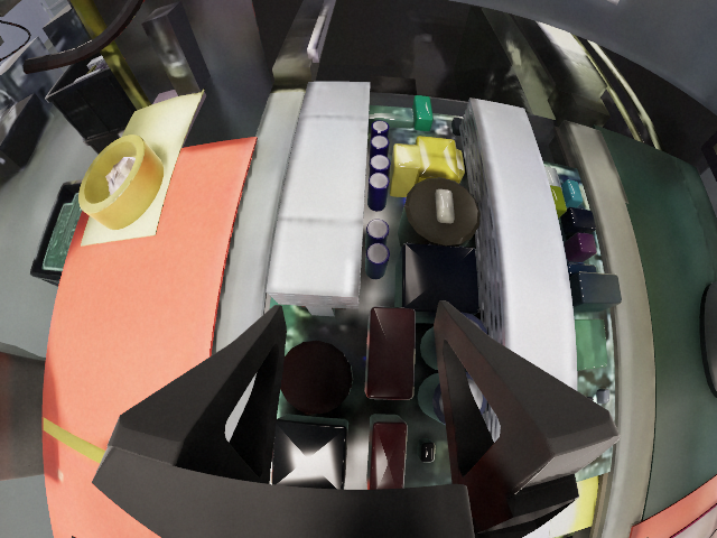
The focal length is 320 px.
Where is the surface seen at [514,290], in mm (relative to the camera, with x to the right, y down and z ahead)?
(99, 14, 184)

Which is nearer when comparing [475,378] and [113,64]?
[475,378]

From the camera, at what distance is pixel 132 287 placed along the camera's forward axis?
9.67 inches

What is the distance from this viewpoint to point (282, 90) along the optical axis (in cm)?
33.2

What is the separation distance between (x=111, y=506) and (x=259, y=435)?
277mm

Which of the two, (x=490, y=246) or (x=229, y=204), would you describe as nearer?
(x=490, y=246)

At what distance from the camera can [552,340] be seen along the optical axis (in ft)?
0.57

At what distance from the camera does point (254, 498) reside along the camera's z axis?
1.56 inches

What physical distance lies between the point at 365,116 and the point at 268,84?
220 millimetres

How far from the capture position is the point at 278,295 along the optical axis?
0.19 m

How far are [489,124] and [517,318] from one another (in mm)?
161

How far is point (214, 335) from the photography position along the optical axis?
0.775 feet

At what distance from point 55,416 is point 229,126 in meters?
0.47

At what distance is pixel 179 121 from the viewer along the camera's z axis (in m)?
0.31

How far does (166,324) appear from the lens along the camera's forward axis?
0.762 feet

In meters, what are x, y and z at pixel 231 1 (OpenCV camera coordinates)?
(-0.138, -0.289, 0.236)

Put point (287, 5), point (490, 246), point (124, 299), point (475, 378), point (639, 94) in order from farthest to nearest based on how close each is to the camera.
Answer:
point (639, 94), point (287, 5), point (124, 299), point (490, 246), point (475, 378)

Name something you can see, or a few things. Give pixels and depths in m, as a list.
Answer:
- pale yellow paper (169, 128): 0.310 m
- yellow tape roll (128, 209): 0.250 m
